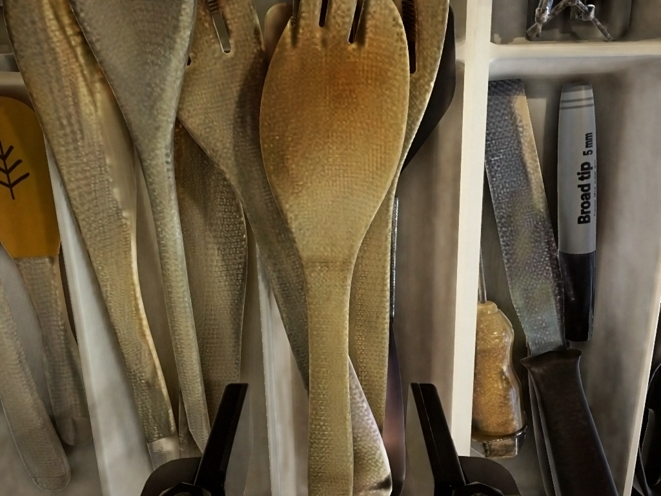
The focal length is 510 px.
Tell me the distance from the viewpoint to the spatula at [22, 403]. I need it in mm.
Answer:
284 millimeters.
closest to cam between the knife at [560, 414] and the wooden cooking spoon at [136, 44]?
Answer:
The wooden cooking spoon.
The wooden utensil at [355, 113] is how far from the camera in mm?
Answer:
195 millimeters.
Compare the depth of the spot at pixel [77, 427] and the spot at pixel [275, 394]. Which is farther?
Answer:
The spot at pixel [77, 427].
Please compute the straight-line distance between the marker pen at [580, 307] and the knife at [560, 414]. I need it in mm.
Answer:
58 millimeters.
